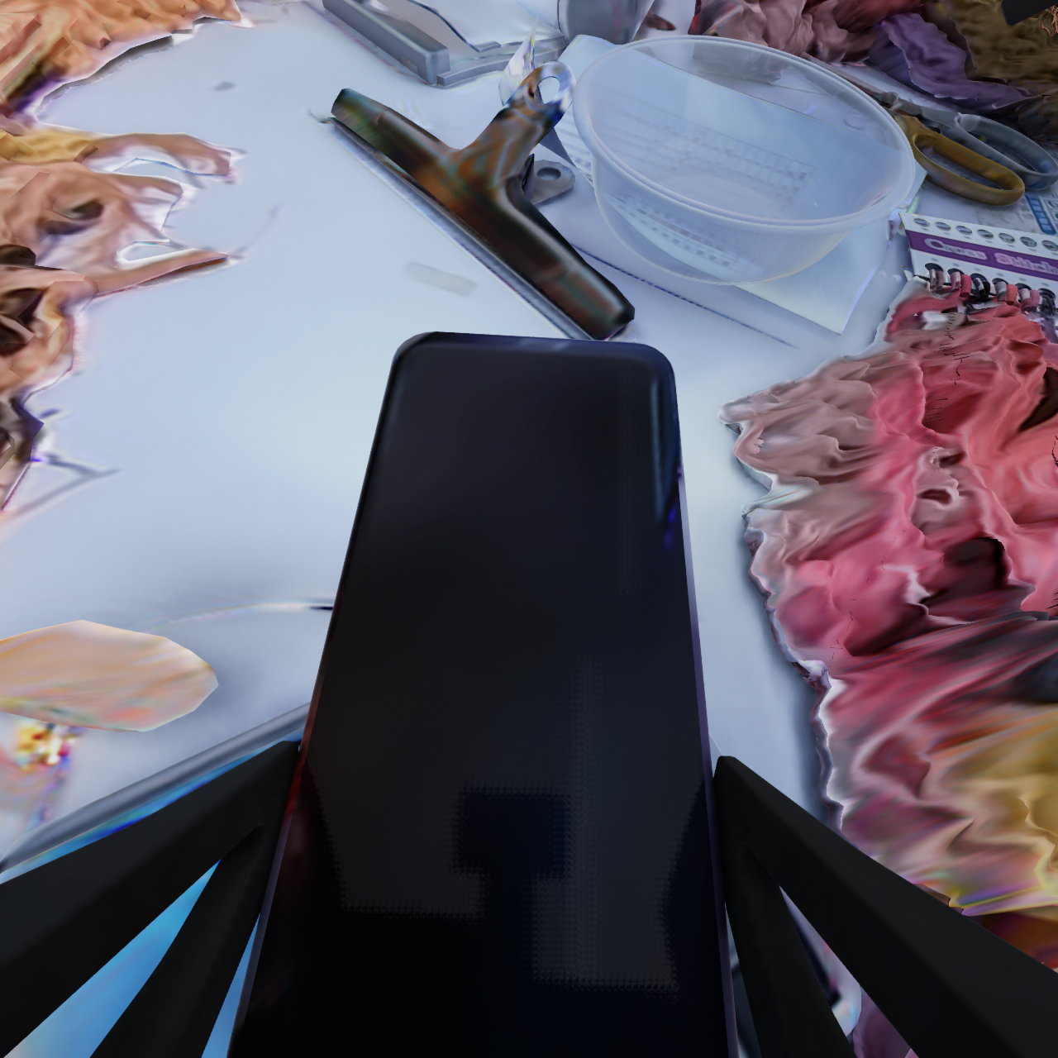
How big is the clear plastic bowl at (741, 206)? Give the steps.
Physical size ≈ 18.2 cm
Edge pixels: (594, 192), (884, 109)
Size in pixels = √((884 − 594)² + (192 − 109)²) = 302 px
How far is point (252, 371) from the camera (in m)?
0.293
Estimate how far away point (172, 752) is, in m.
0.204
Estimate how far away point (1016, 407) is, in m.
0.249
